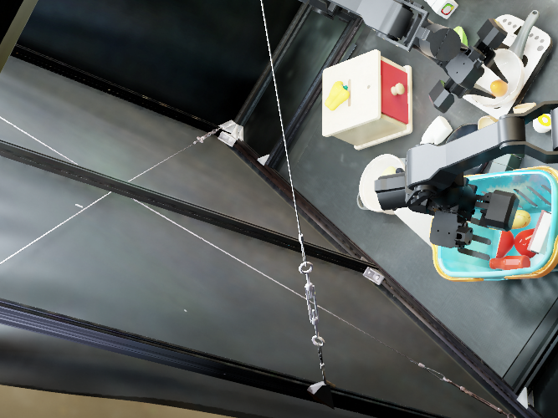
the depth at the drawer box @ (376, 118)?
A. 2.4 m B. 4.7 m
A.
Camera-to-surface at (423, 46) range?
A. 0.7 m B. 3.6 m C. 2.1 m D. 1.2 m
C.
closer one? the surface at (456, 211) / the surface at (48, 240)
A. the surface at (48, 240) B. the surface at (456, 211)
A.
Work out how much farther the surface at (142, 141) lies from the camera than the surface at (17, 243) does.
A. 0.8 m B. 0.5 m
A.
